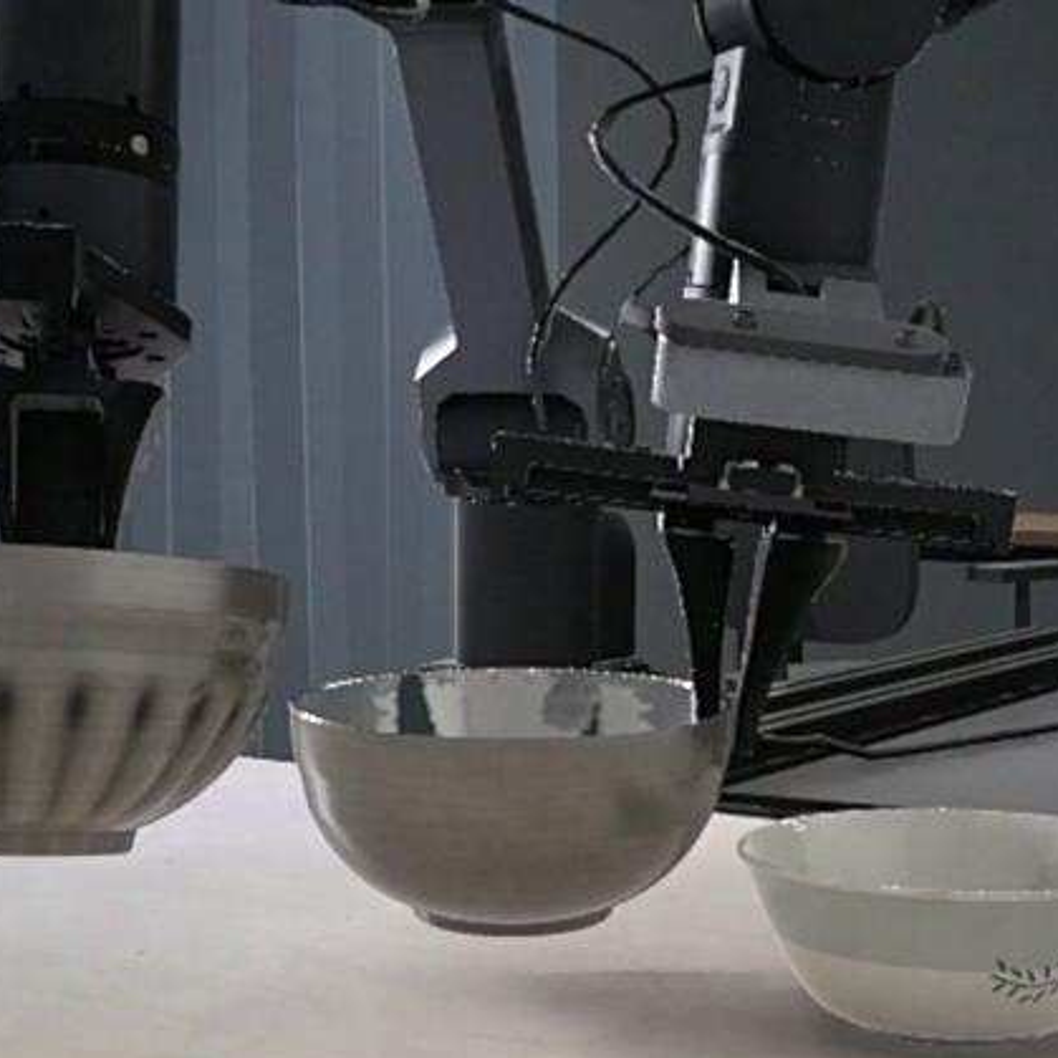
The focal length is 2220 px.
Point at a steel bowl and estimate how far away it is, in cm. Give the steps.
Pixel: (511, 796)
Edges: (308, 801), (717, 801)
Span in the image = 717 − 308 = 409 px
Real span ≈ 12.5 cm
Depth = focal length × real span / span in the image = 2220 × 12.5 / 409 = 67.8 cm
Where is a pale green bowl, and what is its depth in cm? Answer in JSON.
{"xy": [953, 882], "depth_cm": 71.8}
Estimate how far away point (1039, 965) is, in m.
0.611
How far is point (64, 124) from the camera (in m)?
0.596
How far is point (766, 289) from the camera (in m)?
0.653
